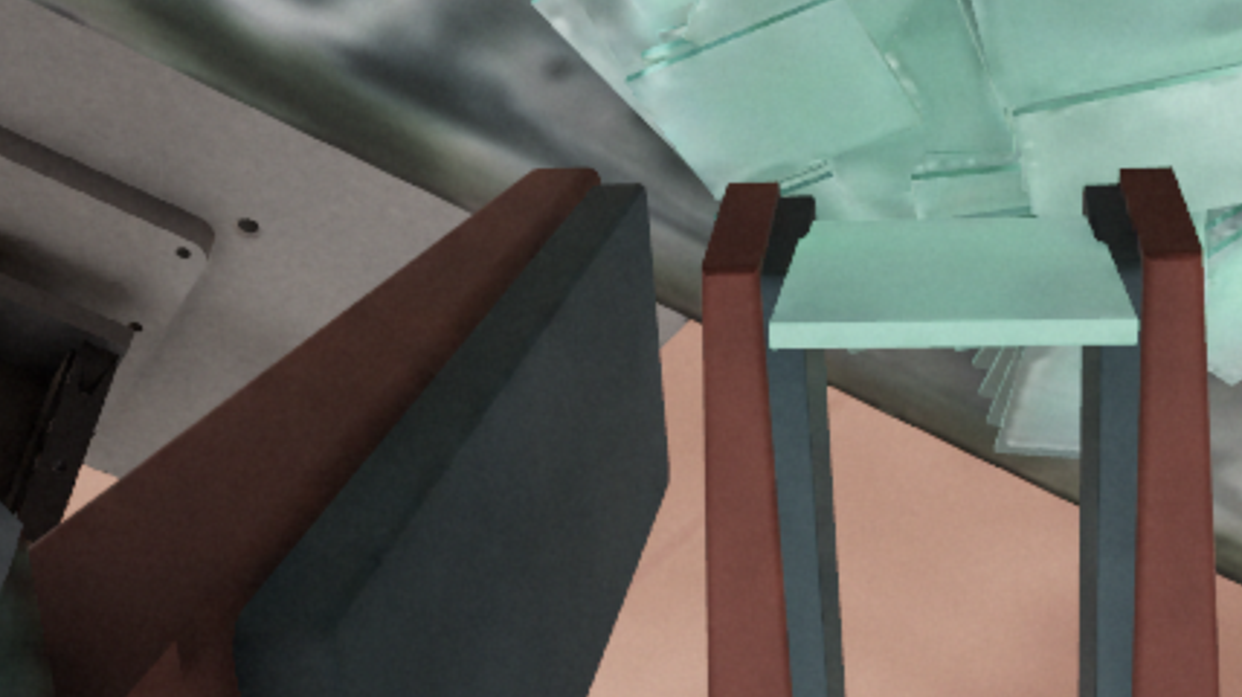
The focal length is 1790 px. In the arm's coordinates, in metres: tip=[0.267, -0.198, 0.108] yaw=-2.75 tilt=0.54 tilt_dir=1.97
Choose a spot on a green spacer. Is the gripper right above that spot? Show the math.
Green spacer: at (1008, 268)
Going straight down, the gripper lands: above the image
Gap right in the image ~ 0.003 m
Gap up in the image ~ -0.013 m
Image right, in the arm's axes = (cos(yaw), sin(yaw)) = (cos(-2.75), sin(-2.75)) = (-0.924, -0.382)
Image up, in the arm's axes = (-sin(yaw), cos(yaw)) = (0.382, -0.924)
Move = gap right * image right + gap up * image up = 0.003 * (-0.924, -0.382) + (-0.013) * (0.382, -0.924) = (-0.008, 0.011) m
Goal = tip + move = (0.267, -0.198) + (-0.008, 0.011) = (0.259, -0.187) m
Distance to move = sqrt((-0.008)**2 + 0.011**2) = 0.014 m
Lined up (within 0.02 m)? 0.014 < 0.02, so yes
